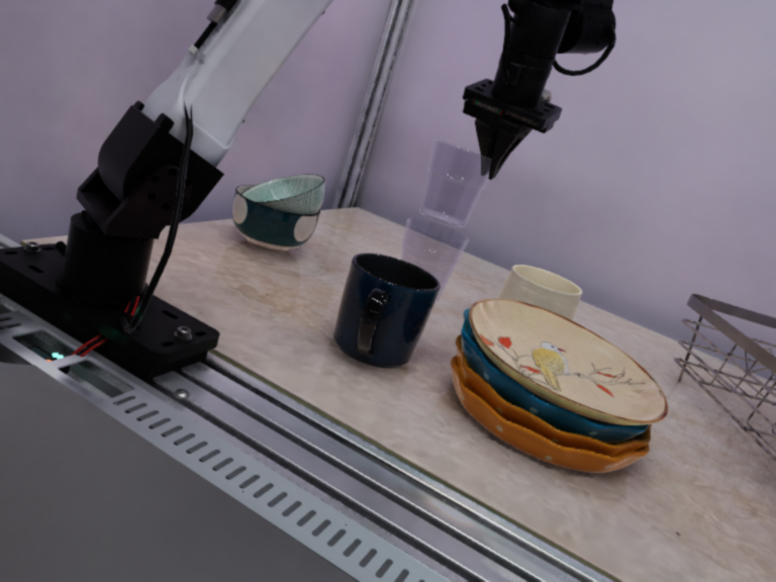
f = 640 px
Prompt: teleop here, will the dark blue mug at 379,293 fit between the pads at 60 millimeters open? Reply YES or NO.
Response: NO.

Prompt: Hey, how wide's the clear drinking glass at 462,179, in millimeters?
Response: 69 millimeters.

